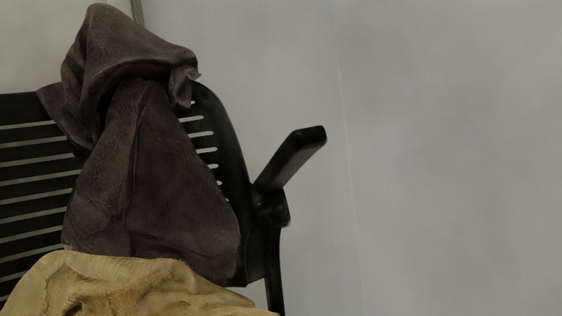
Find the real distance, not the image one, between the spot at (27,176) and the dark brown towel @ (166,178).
19 centimeters.
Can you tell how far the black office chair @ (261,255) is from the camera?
76 centimeters.
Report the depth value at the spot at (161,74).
75 centimeters.
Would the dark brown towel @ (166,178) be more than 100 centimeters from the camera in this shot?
Nope.
